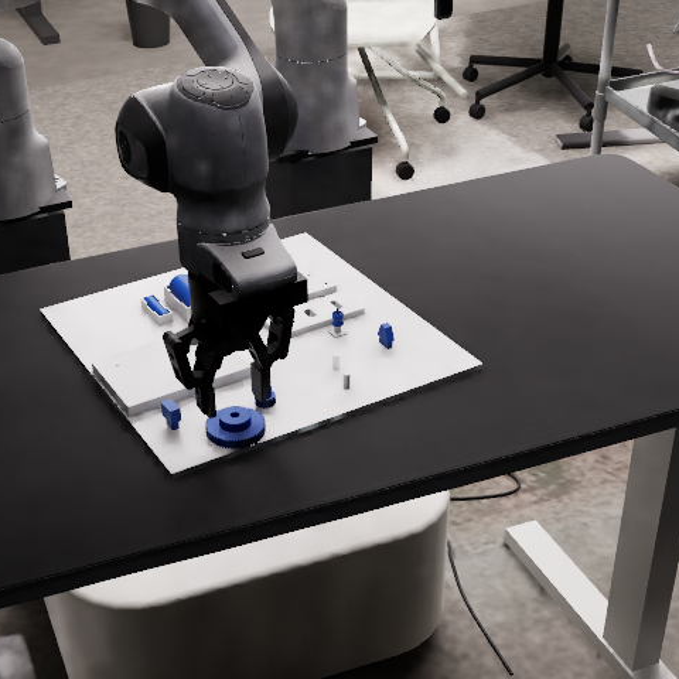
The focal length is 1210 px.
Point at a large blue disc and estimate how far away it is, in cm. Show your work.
Pixel: (241, 422)
Opposite edges: (205, 427), (265, 427)
Span in pixels = 265 - 205 = 60 px
Real span ≈ 6.3 cm
Distance from the camera = focal length · real span / span in pixels = 1210 · 6.3 / 60 = 127.0 cm
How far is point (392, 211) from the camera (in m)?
1.696
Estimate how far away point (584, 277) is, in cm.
150.8
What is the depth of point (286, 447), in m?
1.246
